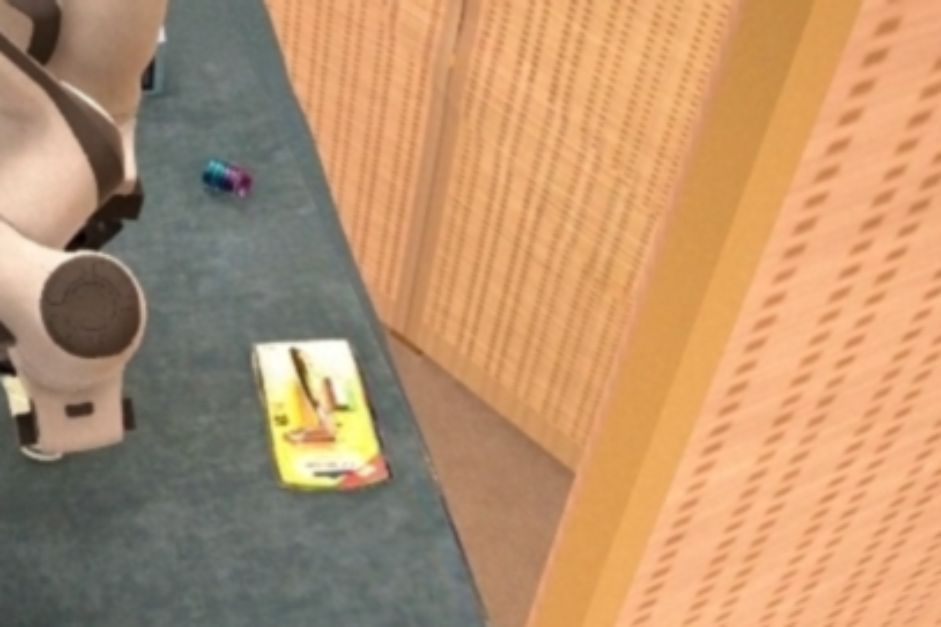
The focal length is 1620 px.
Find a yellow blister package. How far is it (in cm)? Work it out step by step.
Position in the image: (304, 412)
Edge pixels: (266, 425), (374, 403)
Apparent size = √((374 - 266)² + (425 - 403)²) = 110 px
Physical size ≈ 11.1 cm
Depth = focal length · physical size / apparent size = 1620 · 11.1 / 110 = 163.5 cm
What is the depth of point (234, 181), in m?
1.73
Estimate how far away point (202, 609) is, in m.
1.38
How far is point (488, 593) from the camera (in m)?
2.36
